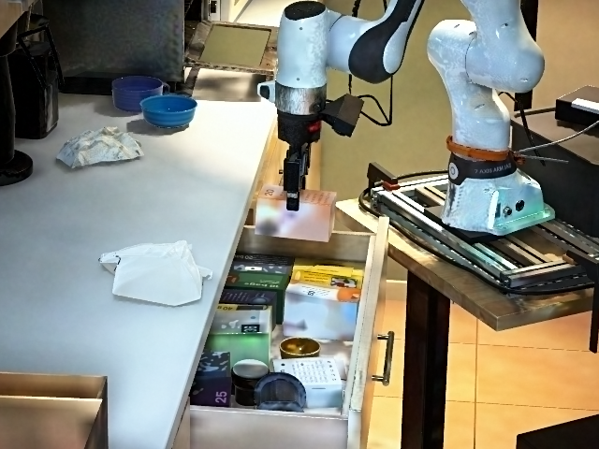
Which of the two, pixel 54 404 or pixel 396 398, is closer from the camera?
pixel 54 404

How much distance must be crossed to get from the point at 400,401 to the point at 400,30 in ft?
5.831

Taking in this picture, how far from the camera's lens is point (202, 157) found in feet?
12.050

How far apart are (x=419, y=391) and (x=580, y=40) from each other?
161.5 centimetres

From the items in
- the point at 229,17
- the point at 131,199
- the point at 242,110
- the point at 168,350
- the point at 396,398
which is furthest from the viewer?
the point at 396,398

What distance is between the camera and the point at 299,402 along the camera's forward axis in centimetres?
303.8

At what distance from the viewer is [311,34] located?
3122 mm

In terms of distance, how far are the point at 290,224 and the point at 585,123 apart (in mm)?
811

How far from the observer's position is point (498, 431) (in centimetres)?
463.1

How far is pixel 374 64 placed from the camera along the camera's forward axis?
3.142m

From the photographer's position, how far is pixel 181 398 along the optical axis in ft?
8.899

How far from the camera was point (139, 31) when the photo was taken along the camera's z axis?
3987mm

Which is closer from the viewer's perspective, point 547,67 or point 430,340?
point 430,340

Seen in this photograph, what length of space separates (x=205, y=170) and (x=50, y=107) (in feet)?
1.206

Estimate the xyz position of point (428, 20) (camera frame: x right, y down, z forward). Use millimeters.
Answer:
(345, -548, 5060)

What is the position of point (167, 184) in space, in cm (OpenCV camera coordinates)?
(-24.7, -7.4, 352.7)

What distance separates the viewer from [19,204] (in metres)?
3.414
